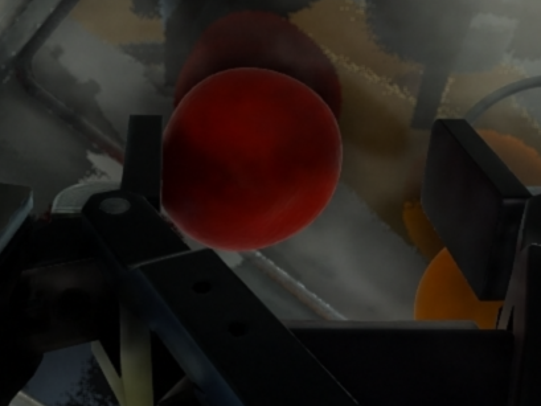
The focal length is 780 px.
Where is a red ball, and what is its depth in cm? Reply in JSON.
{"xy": [245, 169], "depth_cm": 15.1}
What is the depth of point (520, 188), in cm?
13.7
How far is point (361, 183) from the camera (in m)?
0.192
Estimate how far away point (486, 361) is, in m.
0.093
